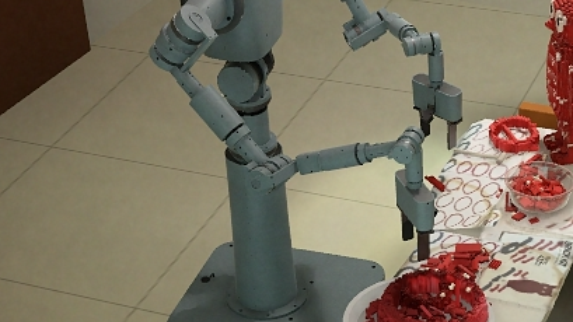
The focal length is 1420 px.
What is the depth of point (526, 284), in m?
3.506
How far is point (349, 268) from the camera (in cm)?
434.6
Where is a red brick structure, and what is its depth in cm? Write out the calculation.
Position in the image: (404, 290)
Edges: (378, 310), (487, 310)
Apparent size = 487 - 378 = 109 px
Actual size ~ 25.7 cm
Depth = focal length * actual size / apparent size = 1420 * 25.7 / 109 = 334.8 cm
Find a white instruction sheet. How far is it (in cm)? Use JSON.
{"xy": [537, 279], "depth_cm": 352.2}
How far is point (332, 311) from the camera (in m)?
4.172
